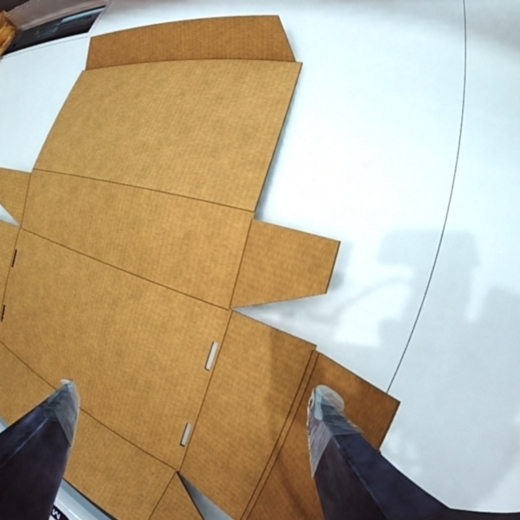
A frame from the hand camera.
> How far away is pixel x=314, y=15 from the hand's fingertips?
A) 21.1 cm
B) 61.6 cm
C) 36.1 cm
C
> How far away is pixel x=53, y=376 from the hand's fingertips?
A) 58.3 cm
B) 112.1 cm
C) 30.3 cm
C
> How far away is pixel x=473, y=145 from the hand's fingertips?
A) 27.7 cm
B) 58.9 cm
A
